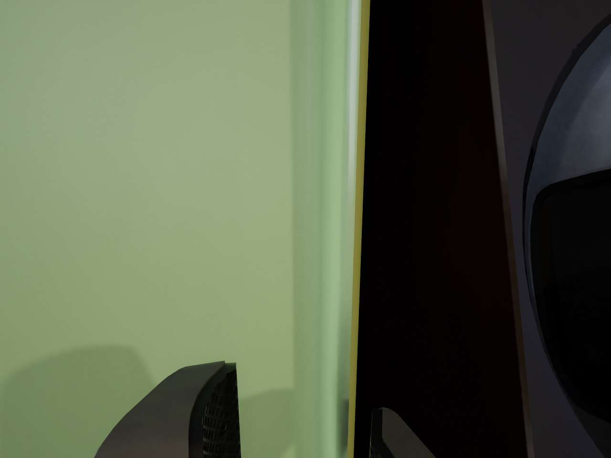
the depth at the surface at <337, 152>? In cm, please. 12.8 cm
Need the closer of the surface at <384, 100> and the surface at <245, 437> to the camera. the surface at <384, 100>
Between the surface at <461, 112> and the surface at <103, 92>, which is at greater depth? the surface at <103, 92>
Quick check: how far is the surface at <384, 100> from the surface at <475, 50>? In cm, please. 2.4 cm
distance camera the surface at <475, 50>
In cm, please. 12.1 cm
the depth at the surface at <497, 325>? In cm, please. 13.9 cm
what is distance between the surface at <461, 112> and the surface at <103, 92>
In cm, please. 10.2 cm
